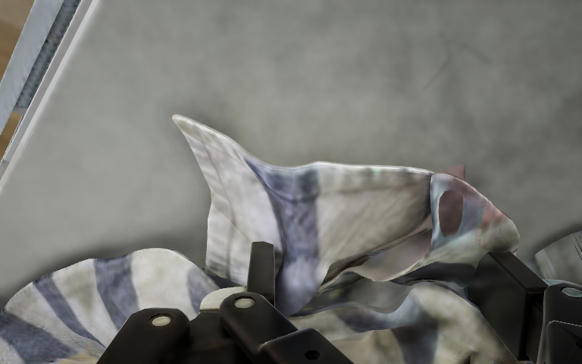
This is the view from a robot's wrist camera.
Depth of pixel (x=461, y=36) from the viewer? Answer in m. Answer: 0.133
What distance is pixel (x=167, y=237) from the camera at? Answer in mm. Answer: 209
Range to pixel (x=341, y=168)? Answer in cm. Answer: 12.0
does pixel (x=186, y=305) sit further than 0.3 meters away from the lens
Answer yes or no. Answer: No.
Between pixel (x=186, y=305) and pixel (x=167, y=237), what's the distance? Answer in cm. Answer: 4.2
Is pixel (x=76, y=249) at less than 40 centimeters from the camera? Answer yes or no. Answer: Yes.
